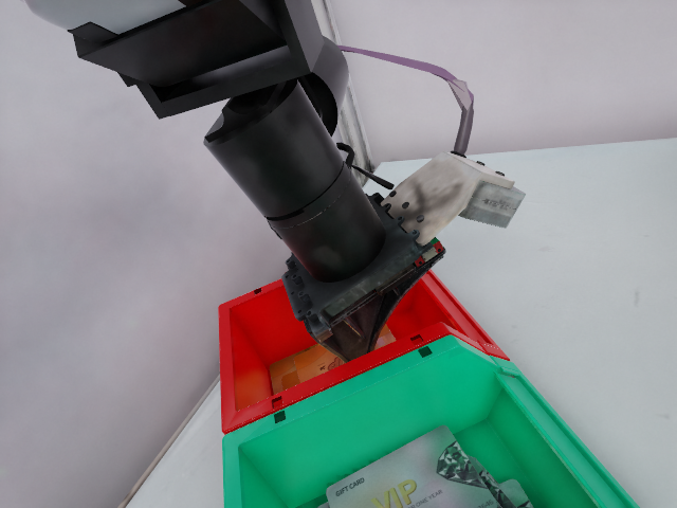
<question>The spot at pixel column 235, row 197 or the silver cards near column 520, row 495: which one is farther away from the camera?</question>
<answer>The spot at pixel column 235, row 197</answer>
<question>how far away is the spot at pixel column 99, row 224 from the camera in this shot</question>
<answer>12.9 inches</answer>
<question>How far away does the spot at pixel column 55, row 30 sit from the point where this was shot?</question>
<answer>11.5 inches</answer>
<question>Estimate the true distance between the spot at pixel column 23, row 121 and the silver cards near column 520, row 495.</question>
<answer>15.7 inches</answer>
